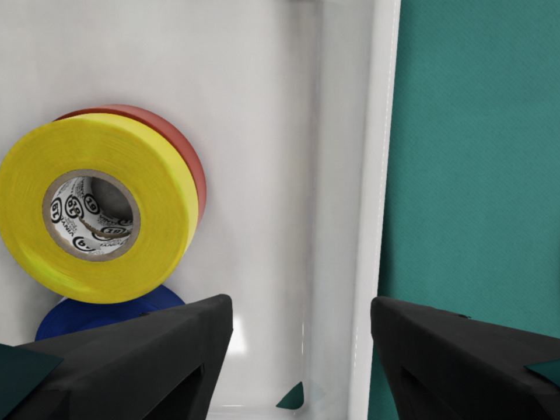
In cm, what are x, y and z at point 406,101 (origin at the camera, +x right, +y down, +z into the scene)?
(5.2, -4.5, 19.4)

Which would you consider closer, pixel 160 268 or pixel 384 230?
pixel 160 268

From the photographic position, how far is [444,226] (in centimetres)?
21.0

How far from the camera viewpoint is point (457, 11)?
18.4cm

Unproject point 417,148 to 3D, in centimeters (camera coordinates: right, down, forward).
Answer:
(5.9, -2.6, 20.0)

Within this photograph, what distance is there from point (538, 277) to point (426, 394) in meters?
0.147

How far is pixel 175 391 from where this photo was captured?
10.0 cm

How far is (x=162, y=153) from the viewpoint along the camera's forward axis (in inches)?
7.11

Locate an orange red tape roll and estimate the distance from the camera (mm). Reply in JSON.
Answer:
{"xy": [125, 112], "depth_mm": 192}

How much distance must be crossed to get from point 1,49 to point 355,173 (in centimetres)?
15.8

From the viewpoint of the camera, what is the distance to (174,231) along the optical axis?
0.612 feet

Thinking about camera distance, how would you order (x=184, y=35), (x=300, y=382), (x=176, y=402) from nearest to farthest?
1. (x=176, y=402)
2. (x=184, y=35)
3. (x=300, y=382)

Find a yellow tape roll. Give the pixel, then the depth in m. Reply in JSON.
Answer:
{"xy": [38, 184], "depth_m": 0.183}

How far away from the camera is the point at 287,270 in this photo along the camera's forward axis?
0.232m

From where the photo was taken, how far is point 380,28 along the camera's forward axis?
0.159 metres

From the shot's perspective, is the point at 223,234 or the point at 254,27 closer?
the point at 254,27

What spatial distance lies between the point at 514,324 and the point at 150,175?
179 millimetres

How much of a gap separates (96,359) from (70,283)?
0.145 m

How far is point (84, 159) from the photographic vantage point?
0.588ft
